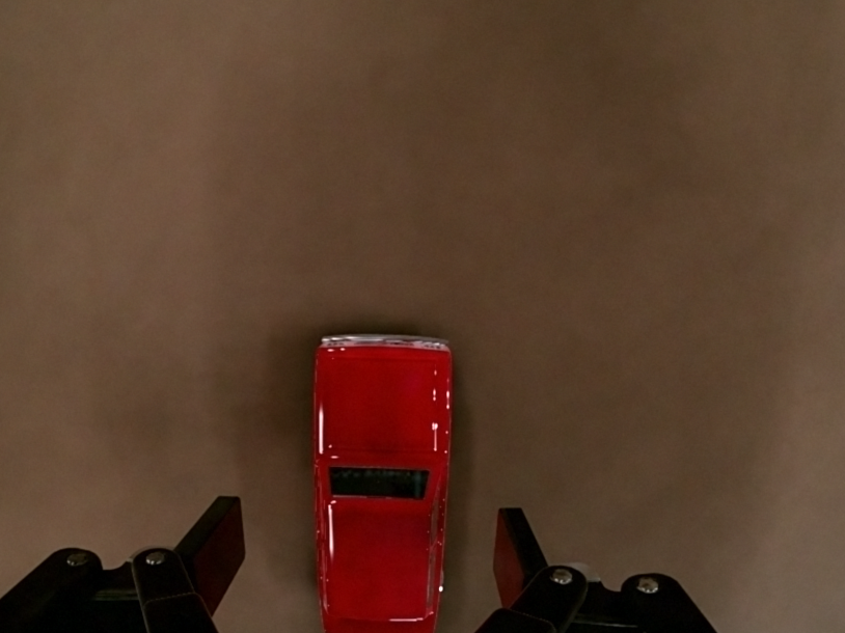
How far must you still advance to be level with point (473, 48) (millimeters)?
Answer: ~34 mm
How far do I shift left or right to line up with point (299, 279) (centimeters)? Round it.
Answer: 3 cm left
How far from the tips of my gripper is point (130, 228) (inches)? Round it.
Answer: ~5 in
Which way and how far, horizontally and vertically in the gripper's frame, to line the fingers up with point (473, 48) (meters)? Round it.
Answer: 0.03 m right and 0.16 m up
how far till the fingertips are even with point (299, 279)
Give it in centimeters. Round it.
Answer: ~3 cm
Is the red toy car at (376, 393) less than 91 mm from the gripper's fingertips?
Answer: yes
